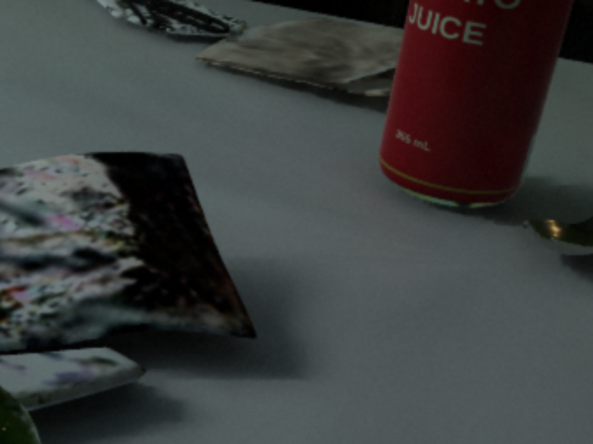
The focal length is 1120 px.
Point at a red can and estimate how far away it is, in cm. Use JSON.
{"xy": [480, 142], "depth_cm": 46.9}
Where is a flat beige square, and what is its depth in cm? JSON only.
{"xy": [299, 49], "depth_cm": 66.6}
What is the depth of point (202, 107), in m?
0.579
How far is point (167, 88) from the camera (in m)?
0.602
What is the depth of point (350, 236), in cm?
45.1
